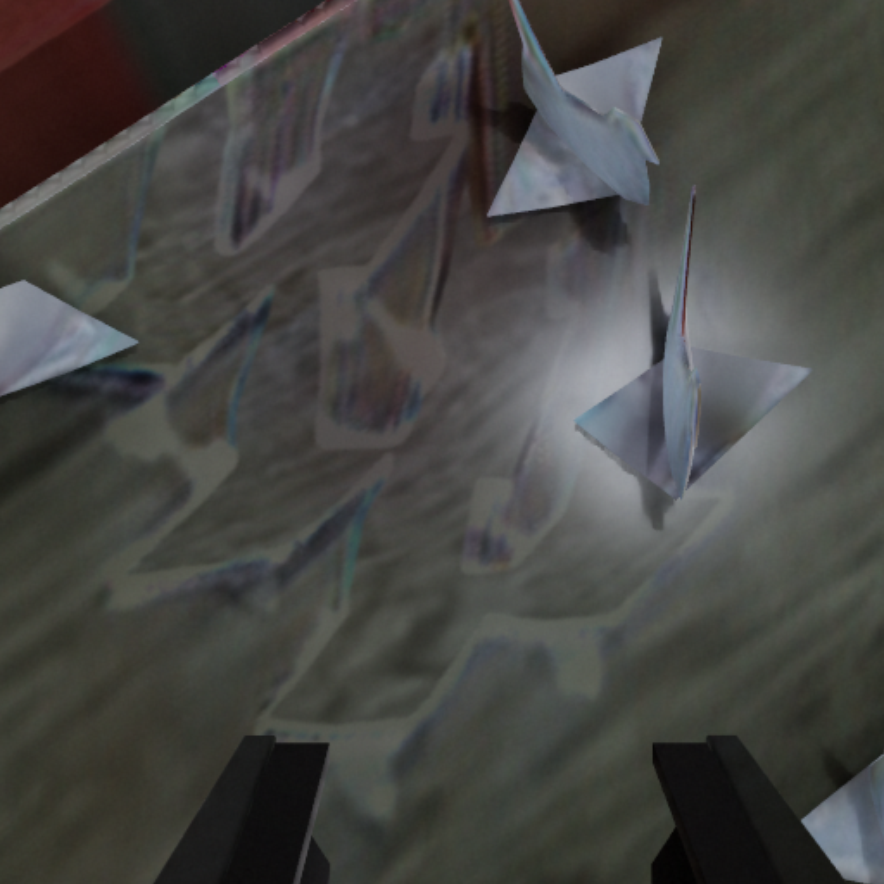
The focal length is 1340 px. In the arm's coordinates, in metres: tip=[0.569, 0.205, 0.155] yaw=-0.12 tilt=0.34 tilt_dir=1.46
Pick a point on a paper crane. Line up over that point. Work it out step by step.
Paper crane: at (641, 420)
Going straight down, the gripper lands at: (483, 780)
Offset right in the image ≈ 0.034 m
Offset up in the image ≈ 0.072 m
Image right, in the arm's axes = (cos(yaw), sin(yaw)) = (cos(-0.12), sin(-0.12)) = (0.993, -0.120)
Image up, in the arm's axes = (-sin(yaw), cos(yaw)) = (0.120, 0.993)
Move = offset right × image right + offset up × image up = 0.034 × (0.993, -0.120) + 0.072 × (0.120, 0.993) = (0.042, 0.067) m
Goal = tip + move = (0.569, 0.205) + (0.042, 0.067) = (0.611, 0.272) m
Length of the move = √(0.042² + 0.067²) = 0.079 m
Already lined up (within 0.02 m)? 0.079 ≥ 0.02, so no
